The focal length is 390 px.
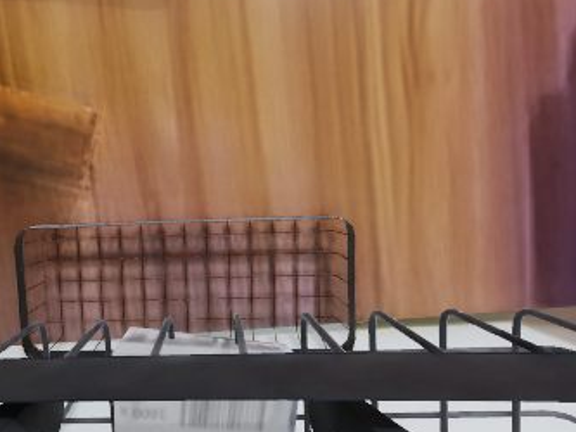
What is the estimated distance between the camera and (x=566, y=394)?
0.083m

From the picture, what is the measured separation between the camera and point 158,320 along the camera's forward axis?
14.33 inches

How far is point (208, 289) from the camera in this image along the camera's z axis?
0.372 meters

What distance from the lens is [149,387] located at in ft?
0.224

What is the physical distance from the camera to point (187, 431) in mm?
113

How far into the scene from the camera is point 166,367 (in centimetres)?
7.6

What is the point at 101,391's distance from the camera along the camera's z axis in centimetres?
6.6
